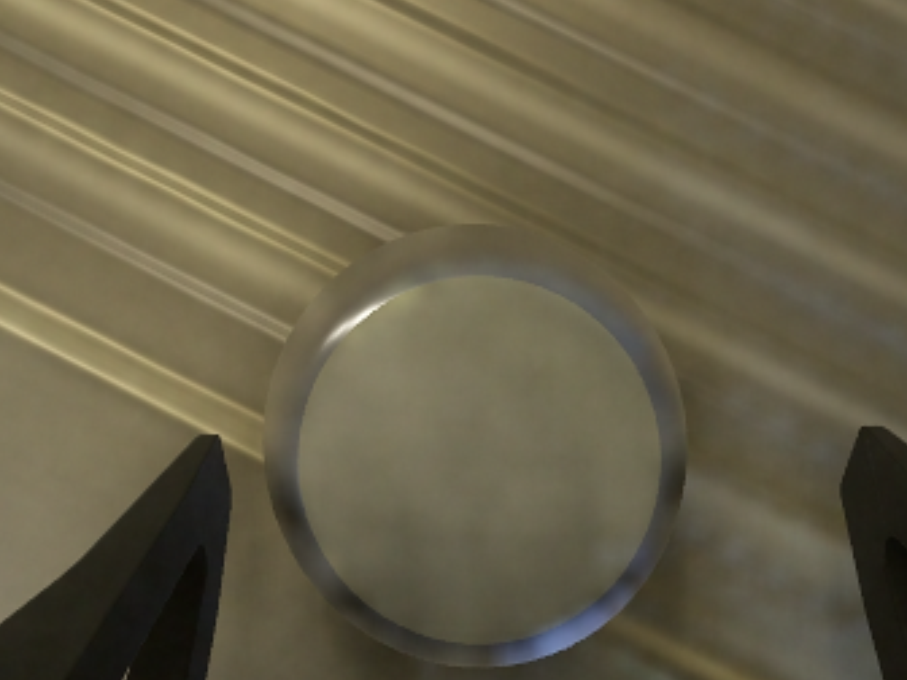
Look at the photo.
Give me the width of the small silver tapered cylinder, please. (in centimeters) Round it. Don't use digits. five centimetres
